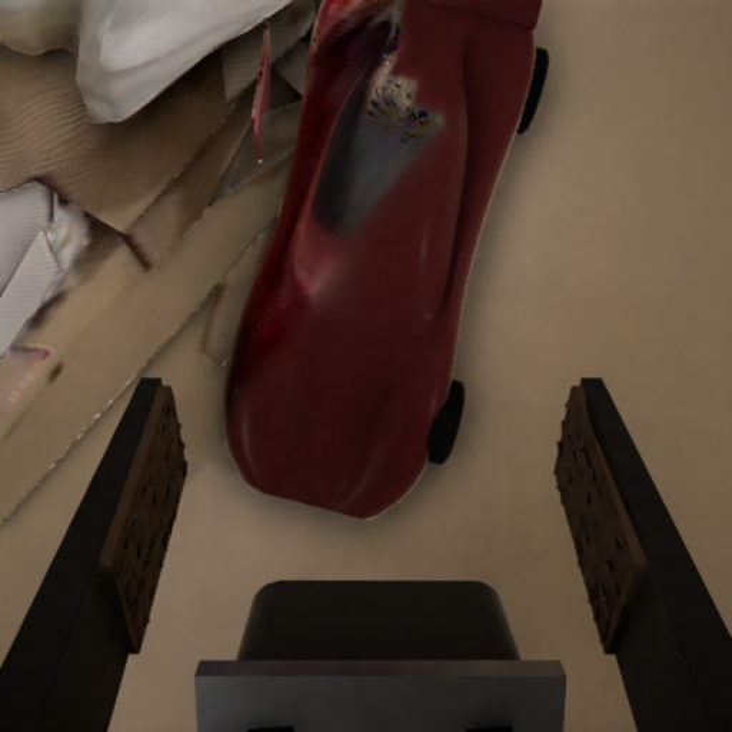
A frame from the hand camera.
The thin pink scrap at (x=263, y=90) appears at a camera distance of 23.8 centimetres.
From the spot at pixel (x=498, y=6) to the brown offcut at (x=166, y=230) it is 12.8 centimetres.
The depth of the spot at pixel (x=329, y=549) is 25.9 centimetres.
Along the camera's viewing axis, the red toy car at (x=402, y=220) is 21.9 centimetres out.
